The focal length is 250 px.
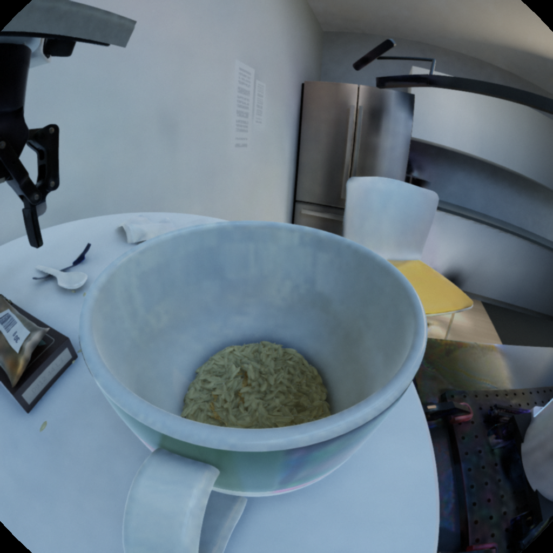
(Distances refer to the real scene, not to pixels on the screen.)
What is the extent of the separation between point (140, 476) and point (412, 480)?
131mm

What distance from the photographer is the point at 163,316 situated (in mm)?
126

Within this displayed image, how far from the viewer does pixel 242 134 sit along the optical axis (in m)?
1.207

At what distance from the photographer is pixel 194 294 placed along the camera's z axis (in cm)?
14.0

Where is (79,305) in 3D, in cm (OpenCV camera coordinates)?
(-19.3, 2.9, 19.5)

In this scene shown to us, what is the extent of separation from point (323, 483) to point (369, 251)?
0.378 ft

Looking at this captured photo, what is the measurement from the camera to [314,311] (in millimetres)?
150

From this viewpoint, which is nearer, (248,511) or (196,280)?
(248,511)

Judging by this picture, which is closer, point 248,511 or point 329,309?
point 248,511

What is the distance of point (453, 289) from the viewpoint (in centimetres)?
81.6

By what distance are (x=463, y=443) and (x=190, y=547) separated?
374mm

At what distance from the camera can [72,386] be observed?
12.1cm

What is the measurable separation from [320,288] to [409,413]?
99 mm

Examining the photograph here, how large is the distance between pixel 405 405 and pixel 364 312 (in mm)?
78

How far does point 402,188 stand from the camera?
96.5 cm

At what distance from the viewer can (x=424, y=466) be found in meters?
0.095

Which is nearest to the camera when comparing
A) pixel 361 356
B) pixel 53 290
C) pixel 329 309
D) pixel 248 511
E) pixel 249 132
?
pixel 248 511

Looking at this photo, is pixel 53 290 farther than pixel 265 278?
Yes

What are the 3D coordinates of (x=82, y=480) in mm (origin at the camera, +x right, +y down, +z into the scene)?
(-99, 105, 72)

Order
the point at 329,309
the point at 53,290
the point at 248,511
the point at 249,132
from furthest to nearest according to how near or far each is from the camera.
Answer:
1. the point at 249,132
2. the point at 53,290
3. the point at 329,309
4. the point at 248,511

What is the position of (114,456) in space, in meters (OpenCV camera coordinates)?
(-0.086, 0.095, 0.091)

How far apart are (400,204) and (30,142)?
116.6cm

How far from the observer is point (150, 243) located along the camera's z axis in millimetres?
107
